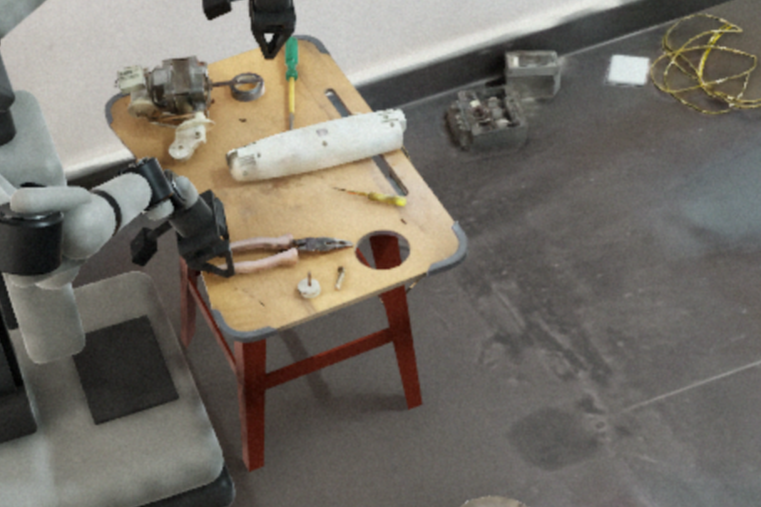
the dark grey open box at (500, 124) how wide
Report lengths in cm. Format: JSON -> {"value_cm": 16}
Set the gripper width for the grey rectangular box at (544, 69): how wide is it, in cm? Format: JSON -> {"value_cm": 12}
